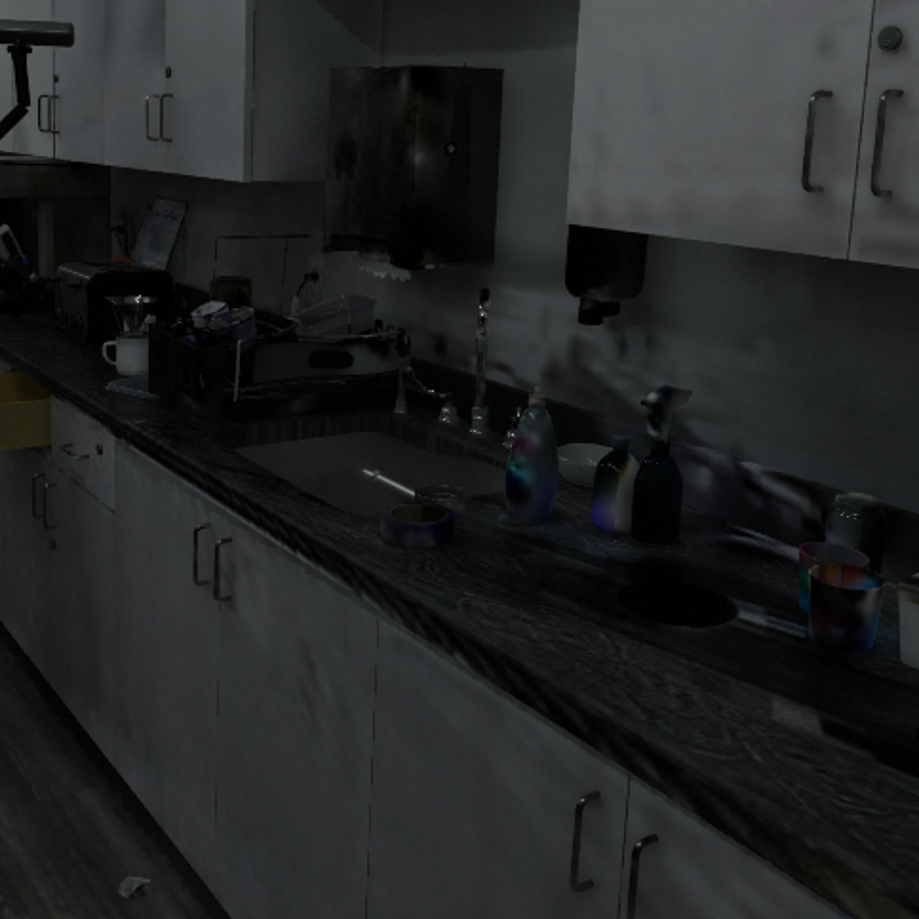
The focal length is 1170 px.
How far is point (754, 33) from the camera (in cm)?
132.9
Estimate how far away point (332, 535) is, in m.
1.673
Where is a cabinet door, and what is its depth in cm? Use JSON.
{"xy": [94, 689], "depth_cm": 253.7}
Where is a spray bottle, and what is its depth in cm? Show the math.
Location: (659, 516)
Endpoints: (653, 544), (667, 384)
Size in the image = sqrt((667 - 653)**2 + (544 - 384)**2) = 161 px
Physical size ~ 22.9 cm
Depth = focal length * physical size / size in the image = 1170 * 22.9 / 161 = 166.4 cm
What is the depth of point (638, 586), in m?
1.537
